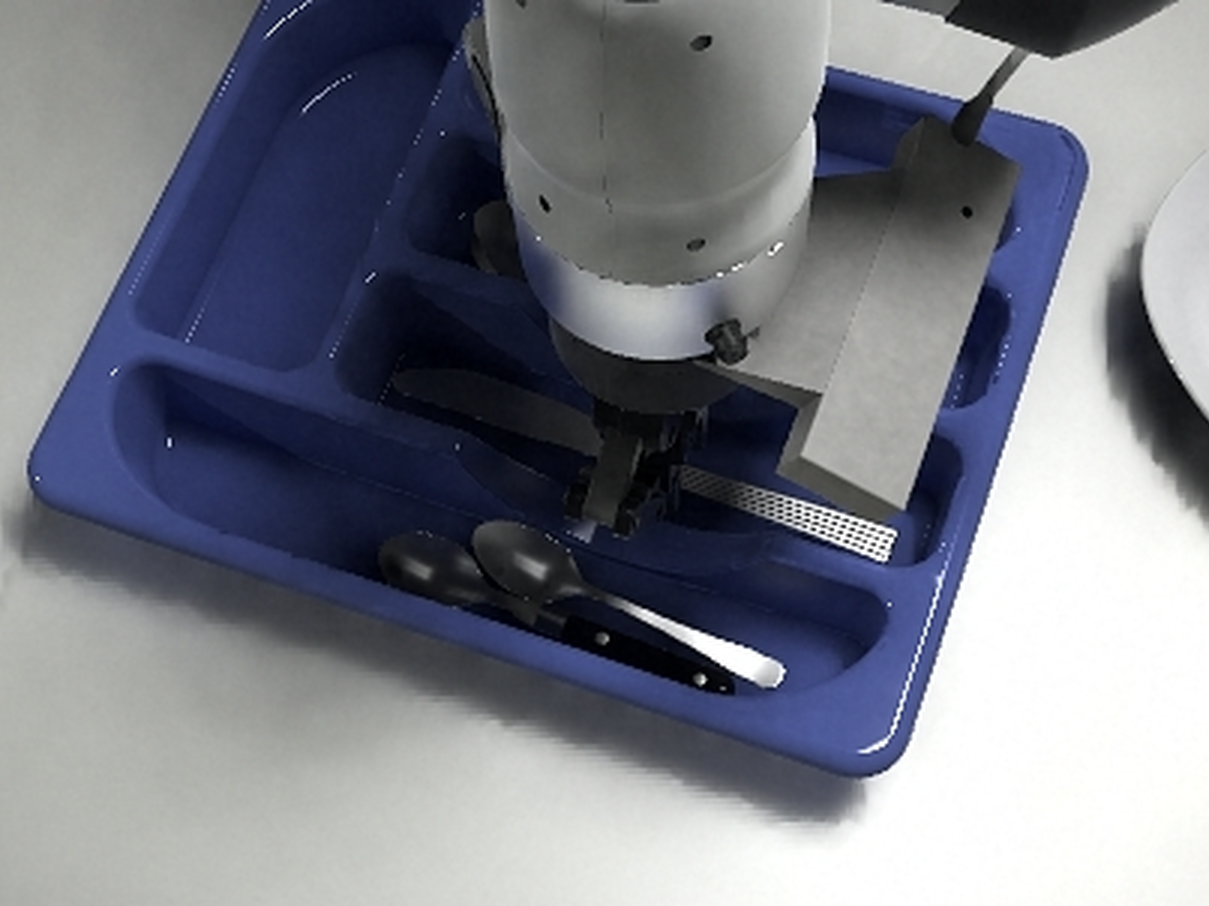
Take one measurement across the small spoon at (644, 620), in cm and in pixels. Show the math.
True size: about 13.0 cm
Edge pixels: (474, 535), (776, 686)
Size in pixels = sqrt((776 - 474)^2 + (686 - 535)^2) = 338 px
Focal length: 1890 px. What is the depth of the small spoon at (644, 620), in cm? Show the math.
Depth = focal length * true size / size in pixels = 1890 * 13.0 / 338 = 72.7 cm
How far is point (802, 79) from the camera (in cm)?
46.5
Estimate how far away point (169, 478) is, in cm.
76.2
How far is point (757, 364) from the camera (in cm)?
56.7
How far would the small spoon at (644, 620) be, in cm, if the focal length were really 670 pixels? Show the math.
Depth = focal length * true size / size in pixels = 670 * 13.0 / 338 = 25.8 cm
